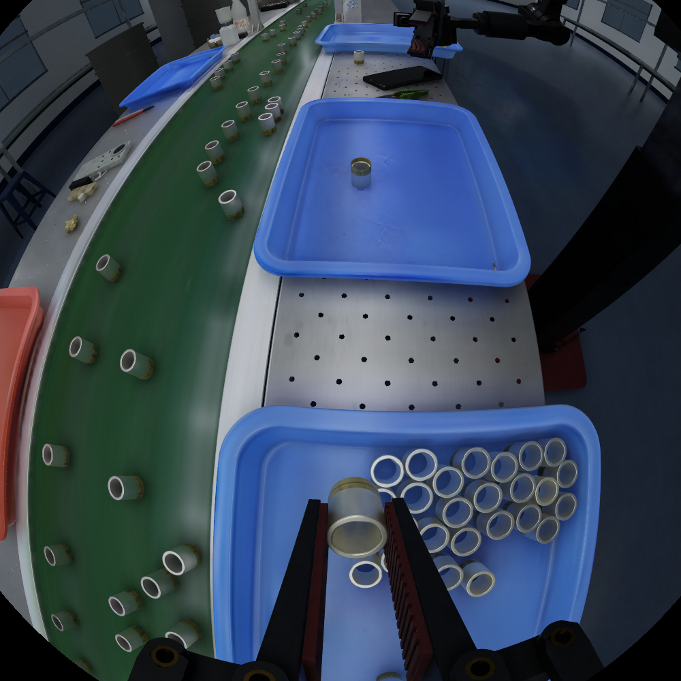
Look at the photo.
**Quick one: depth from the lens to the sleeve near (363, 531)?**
11.2 cm

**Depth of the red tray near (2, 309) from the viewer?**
31.6 cm

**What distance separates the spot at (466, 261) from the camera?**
27.8 cm

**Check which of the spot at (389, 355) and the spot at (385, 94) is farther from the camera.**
the spot at (385, 94)

